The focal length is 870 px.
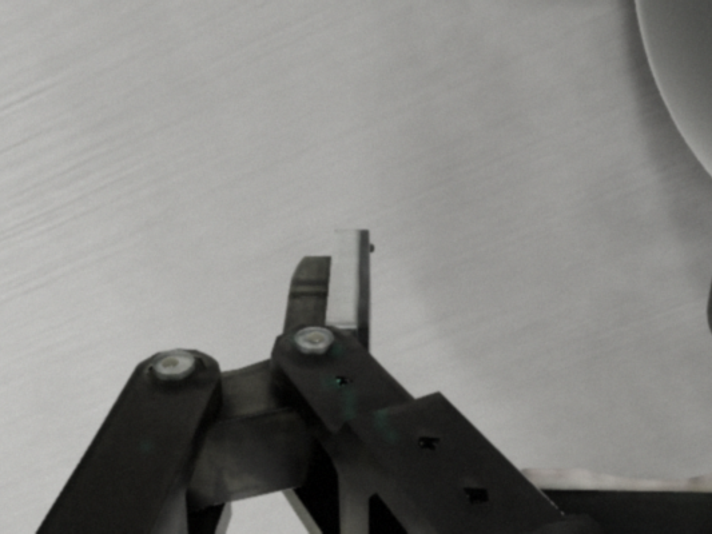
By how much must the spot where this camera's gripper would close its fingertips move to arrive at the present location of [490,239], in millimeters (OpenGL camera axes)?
(16, 8, -158)

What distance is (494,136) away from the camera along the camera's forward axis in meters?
0.31

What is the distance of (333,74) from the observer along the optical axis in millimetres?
297

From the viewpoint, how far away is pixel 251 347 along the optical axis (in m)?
0.34

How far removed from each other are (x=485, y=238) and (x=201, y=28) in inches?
5.00

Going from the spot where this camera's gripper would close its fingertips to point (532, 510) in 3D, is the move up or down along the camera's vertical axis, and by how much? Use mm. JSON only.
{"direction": "down", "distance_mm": 25}

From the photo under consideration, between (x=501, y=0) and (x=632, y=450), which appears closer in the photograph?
(x=501, y=0)

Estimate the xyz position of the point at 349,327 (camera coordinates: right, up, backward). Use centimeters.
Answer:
(-0.1, -0.9, -12.5)

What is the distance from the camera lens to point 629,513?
0.09 m

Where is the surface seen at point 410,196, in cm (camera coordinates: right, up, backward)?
(2.0, 2.6, -31.7)

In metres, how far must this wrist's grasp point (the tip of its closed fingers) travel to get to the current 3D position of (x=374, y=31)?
0.15

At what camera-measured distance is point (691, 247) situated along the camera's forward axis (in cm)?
32.9

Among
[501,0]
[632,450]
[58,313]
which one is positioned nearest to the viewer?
[501,0]

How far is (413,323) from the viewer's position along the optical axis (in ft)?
1.12

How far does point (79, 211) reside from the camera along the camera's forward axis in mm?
317

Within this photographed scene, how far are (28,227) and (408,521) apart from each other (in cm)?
26.8

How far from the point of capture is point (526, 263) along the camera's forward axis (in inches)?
13.00

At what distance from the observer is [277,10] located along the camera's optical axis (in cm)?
28.7

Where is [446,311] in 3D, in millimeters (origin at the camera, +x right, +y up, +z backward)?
(35, -17, -338)

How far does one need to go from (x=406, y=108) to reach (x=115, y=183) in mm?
108

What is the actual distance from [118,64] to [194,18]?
1.23 inches

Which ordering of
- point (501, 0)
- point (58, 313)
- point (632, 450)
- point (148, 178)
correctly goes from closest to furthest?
point (501, 0) < point (148, 178) < point (58, 313) < point (632, 450)

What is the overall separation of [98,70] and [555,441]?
0.766 ft

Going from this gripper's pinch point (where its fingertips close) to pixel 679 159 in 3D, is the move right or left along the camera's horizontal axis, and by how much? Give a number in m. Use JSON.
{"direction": "right", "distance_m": 0.081}

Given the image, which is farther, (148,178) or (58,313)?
(58,313)

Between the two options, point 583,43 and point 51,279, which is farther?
point 51,279

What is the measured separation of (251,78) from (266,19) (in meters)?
0.02
